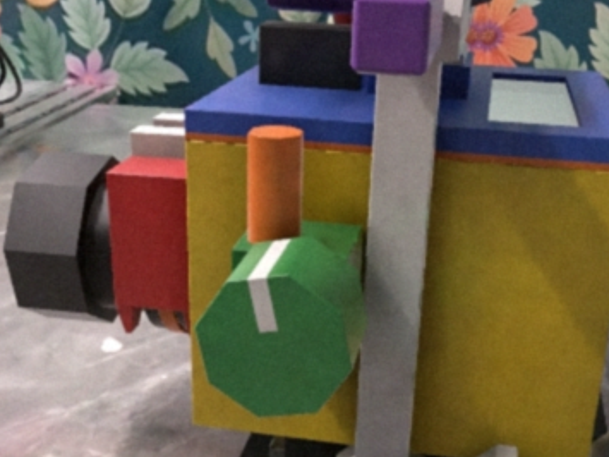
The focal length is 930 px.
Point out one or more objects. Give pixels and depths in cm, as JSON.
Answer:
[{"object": "lever", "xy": [405, 42], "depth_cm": 16.6}, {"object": "knob", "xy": [275, 356], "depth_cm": 19.4}]

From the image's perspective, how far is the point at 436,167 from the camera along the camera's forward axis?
0.226 meters

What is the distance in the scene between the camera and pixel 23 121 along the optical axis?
78.4 centimetres

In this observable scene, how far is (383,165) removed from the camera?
21.9cm

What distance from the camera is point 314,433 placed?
257 mm

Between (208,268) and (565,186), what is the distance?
0.094 meters

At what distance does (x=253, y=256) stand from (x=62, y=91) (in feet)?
2.466

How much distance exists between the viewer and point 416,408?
248 mm

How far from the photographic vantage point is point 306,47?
0.863 feet

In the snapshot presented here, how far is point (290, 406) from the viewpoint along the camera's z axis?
19.7 centimetres

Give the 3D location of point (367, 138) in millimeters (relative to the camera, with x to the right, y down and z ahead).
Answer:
(16, -22, 227)

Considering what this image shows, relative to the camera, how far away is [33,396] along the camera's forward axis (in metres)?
0.353

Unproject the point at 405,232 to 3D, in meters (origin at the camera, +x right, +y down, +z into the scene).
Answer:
(0.024, 0.001, 0.222)
